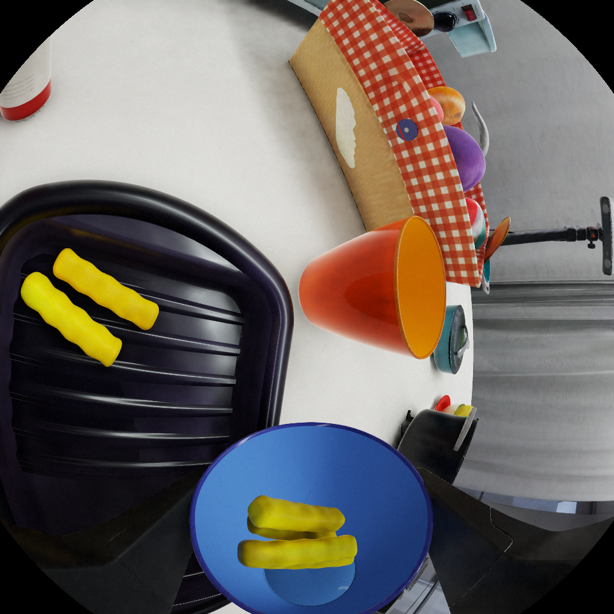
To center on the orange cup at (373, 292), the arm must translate right.
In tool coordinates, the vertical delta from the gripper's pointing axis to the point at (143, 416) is 1.0 cm up.
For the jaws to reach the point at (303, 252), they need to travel 0.2 cm left, 9.2 cm up and 10.8 cm forward.
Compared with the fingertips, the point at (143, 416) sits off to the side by 7.9 cm left.
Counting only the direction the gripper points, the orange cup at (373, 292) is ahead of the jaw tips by 4.4 cm.
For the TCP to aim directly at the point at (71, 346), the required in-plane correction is 10.2 cm left and 4.7 cm up.
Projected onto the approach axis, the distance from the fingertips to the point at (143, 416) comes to 2.3 cm.
